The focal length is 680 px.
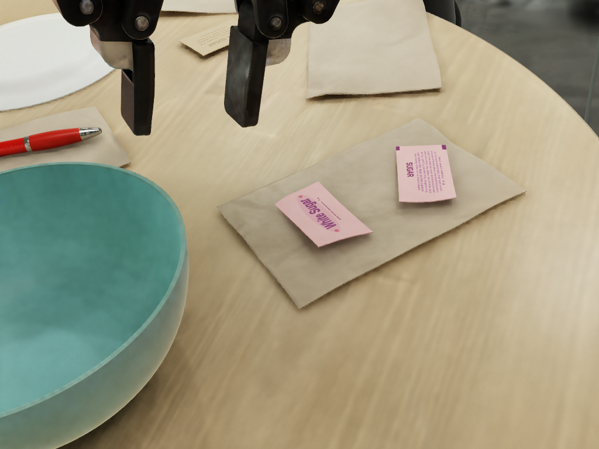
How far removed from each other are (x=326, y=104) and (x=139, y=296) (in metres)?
0.228

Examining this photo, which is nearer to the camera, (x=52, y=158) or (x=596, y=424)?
(x=596, y=424)

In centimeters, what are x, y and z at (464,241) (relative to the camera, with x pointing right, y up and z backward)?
(9.7, -1.0, -40.0)

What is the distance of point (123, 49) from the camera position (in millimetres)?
244

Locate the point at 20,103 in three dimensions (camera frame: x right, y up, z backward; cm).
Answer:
(-23.4, 10.2, -57.2)

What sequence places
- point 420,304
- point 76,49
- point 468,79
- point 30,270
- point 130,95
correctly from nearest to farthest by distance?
point 130,95 → point 420,304 → point 30,270 → point 468,79 → point 76,49

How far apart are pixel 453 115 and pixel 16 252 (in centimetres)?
31.2

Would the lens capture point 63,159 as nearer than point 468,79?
Yes

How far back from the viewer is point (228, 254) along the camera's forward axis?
1.349 ft

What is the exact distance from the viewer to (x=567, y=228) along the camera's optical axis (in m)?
0.400

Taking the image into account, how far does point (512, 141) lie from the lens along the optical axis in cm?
46.9

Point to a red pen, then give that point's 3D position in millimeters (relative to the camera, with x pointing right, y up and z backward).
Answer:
(68, 135), at (-171, 66, -505)

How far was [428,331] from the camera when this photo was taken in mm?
353

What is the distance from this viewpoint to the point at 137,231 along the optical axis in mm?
382

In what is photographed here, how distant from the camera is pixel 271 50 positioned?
273 mm

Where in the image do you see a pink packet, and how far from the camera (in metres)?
(430, 172), 0.438 metres

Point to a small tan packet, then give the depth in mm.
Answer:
(221, 34), 626 mm

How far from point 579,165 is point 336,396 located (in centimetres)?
23.3

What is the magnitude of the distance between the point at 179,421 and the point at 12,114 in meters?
0.351

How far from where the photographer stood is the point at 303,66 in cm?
57.7
